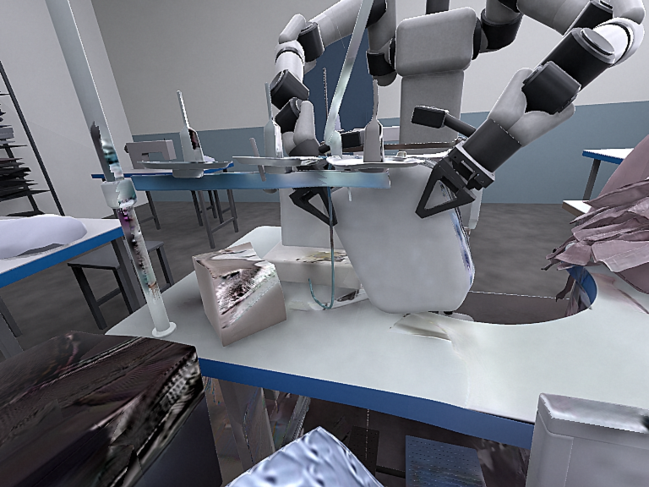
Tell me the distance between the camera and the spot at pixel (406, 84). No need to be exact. 84 cm.
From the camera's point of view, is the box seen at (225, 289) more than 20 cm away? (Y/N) Y.
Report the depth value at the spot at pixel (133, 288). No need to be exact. 129 cm.
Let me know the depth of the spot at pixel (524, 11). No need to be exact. 63 cm.
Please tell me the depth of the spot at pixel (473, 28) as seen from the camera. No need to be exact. 72 cm.
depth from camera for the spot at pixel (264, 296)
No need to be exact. 49 cm.
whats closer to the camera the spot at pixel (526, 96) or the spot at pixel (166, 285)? The spot at pixel (526, 96).
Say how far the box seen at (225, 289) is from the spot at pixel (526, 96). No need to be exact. 48 cm.
